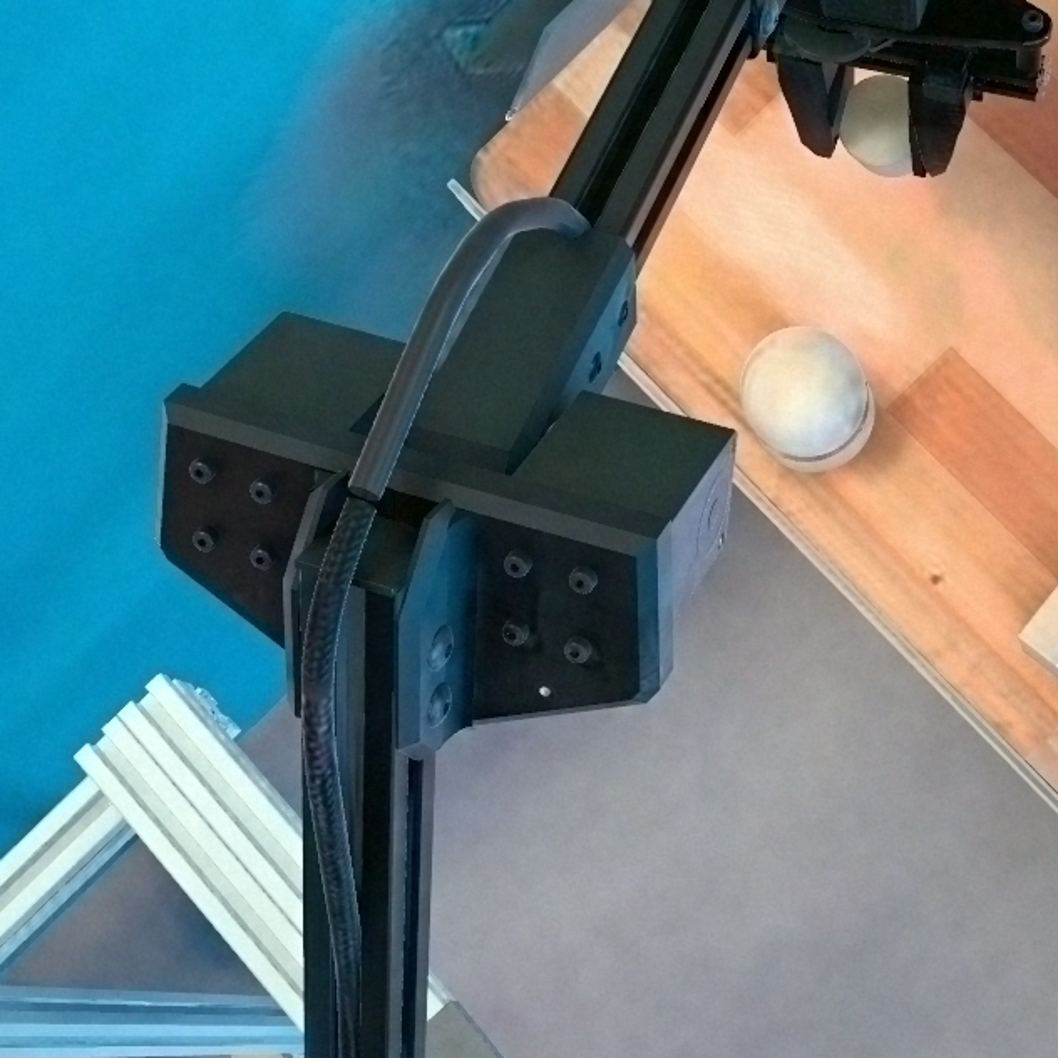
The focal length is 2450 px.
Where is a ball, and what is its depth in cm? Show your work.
Position in the image: (822, 394)
Edge pixels: (803, 326), (803, 457)
Size in the image = 457 - 326 = 131 px
Physical size ≈ 4.2 cm
Depth = focal length × physical size / size in the image = 2450 × 4.2 / 131 = 78.5 cm
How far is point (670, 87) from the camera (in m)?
0.535
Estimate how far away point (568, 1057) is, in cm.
135.5
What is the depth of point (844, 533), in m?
0.818
